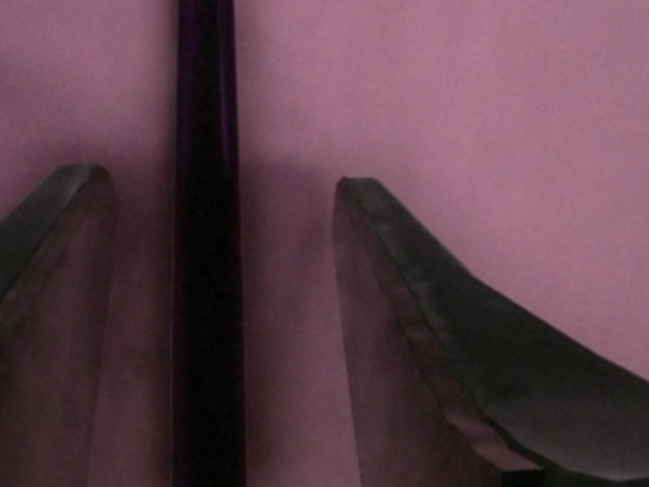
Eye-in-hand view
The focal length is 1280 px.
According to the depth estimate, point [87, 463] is 13.7 cm from the camera.
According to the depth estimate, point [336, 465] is 17.0 cm from the camera.
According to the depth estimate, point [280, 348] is 16.7 cm from the camera.
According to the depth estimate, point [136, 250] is 16.2 cm from the camera.
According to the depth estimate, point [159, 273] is 16.3 cm from the camera.
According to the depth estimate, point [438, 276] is 11.2 cm from the camera.
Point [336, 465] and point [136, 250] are 3.9 cm apart.
